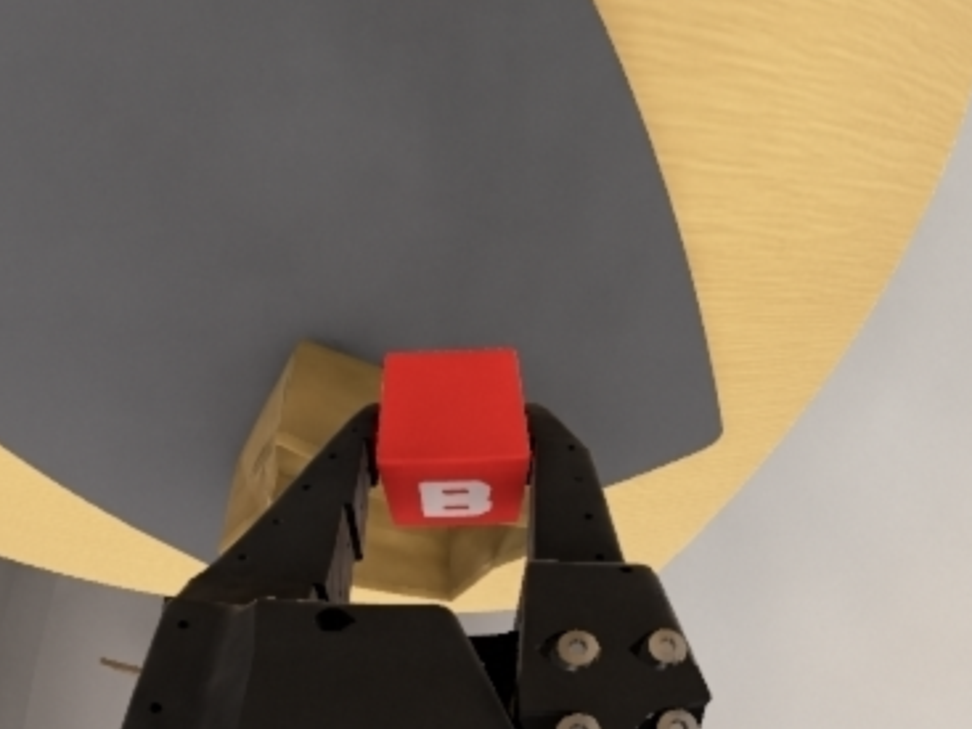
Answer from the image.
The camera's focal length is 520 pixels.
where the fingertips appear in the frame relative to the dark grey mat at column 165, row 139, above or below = below
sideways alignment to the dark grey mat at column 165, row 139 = left by 0.08 metres
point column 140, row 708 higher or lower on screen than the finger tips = lower
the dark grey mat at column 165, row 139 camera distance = 0.13 metres
